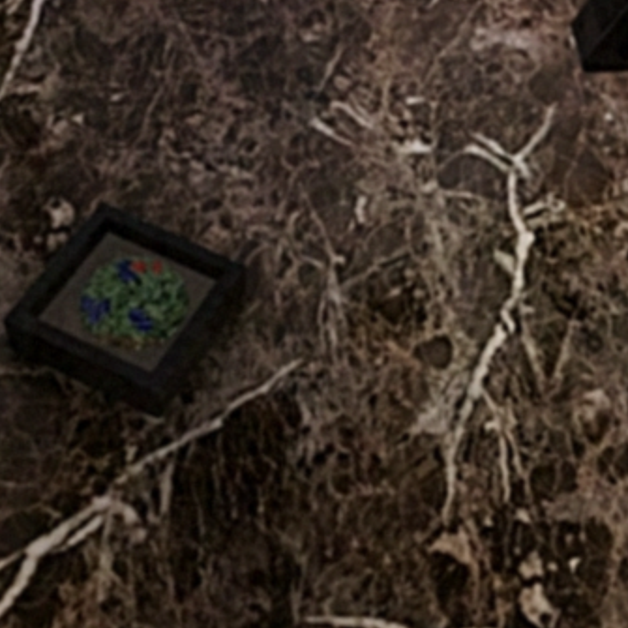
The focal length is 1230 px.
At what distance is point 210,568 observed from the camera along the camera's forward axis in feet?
1.48

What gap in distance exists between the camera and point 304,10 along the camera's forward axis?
62.5 cm

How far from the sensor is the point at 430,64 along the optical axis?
1.994ft

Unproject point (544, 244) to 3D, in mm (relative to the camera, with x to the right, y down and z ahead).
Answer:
(103, -31, 546)

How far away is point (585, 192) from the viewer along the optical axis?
56.5 centimetres

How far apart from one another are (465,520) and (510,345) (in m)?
0.08

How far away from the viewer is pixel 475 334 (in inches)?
20.29

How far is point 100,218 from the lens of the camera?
0.51 m

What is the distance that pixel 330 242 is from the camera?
539mm

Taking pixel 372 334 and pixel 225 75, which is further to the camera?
pixel 225 75

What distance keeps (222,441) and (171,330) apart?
0.05 m

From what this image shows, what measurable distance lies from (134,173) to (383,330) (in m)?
0.14

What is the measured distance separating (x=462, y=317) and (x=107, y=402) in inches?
5.90

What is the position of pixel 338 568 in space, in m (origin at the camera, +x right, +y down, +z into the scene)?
(0.009, 0.092, 0.453)

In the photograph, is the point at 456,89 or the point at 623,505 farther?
the point at 456,89

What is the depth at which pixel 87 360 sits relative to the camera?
0.47m

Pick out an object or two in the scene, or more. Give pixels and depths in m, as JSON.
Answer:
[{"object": "black brooch case", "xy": [32, 319], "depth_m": 0.481}]

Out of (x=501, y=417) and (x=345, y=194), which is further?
(x=345, y=194)
